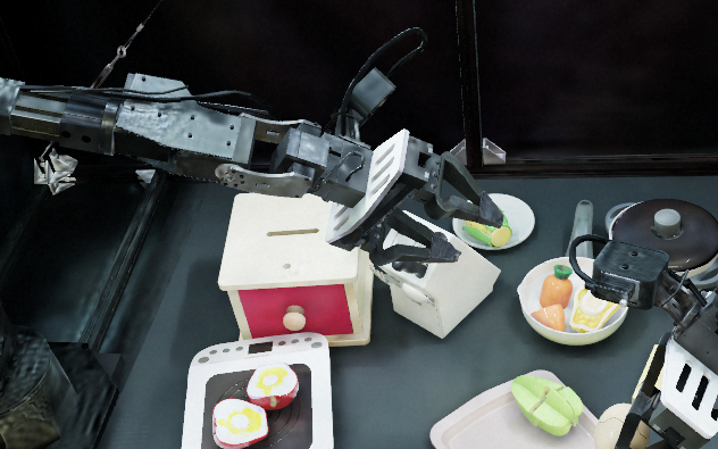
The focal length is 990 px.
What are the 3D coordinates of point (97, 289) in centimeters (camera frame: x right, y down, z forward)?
(-32.6, 8.1, 123.5)

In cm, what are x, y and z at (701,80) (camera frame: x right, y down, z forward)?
(40.5, -17.1, 117.7)

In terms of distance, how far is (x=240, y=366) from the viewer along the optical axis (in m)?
1.064

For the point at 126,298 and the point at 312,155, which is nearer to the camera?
the point at 312,155

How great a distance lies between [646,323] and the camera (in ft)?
3.545

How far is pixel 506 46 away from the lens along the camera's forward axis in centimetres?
117.9

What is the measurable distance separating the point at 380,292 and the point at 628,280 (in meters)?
0.479

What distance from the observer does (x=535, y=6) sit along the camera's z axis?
1.138 m

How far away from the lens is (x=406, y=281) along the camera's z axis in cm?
103.9

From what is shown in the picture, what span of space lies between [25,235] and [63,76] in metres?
0.218

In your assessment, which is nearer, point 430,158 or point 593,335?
point 430,158

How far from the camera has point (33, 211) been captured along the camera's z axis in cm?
133.5

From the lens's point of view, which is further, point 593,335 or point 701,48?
point 701,48

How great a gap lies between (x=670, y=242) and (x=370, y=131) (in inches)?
16.34

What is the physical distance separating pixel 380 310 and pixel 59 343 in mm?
366

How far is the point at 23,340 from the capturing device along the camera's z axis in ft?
3.391

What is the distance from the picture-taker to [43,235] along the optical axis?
1.325 meters
